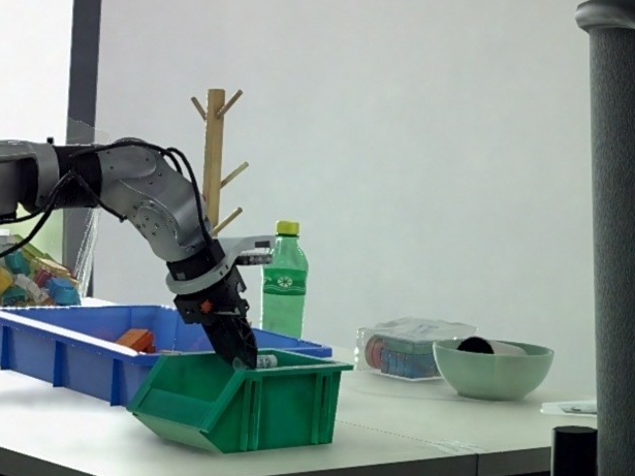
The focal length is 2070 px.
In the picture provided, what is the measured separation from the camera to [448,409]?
2.270 m

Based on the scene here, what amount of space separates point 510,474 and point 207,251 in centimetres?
37.9

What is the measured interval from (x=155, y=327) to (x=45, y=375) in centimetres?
25.9

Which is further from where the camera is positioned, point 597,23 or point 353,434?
point 353,434

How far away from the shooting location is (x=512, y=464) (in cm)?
203.7

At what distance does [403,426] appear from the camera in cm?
213.4

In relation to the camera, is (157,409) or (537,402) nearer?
(157,409)

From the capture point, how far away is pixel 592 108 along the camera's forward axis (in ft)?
5.935

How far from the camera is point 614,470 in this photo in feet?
5.733

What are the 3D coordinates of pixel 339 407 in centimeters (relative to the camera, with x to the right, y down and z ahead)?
(2.3, 18.3, 223.8)

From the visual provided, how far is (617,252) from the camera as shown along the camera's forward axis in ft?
5.607

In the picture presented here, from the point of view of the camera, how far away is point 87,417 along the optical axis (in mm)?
2074

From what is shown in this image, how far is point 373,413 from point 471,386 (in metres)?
0.173

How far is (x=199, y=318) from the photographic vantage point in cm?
196.3

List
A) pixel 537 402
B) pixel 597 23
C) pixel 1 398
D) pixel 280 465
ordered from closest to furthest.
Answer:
pixel 597 23
pixel 280 465
pixel 1 398
pixel 537 402

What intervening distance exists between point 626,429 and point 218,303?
1.448 feet

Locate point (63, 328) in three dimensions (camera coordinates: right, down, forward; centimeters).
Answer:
(-30.0, 10.7, 244.8)
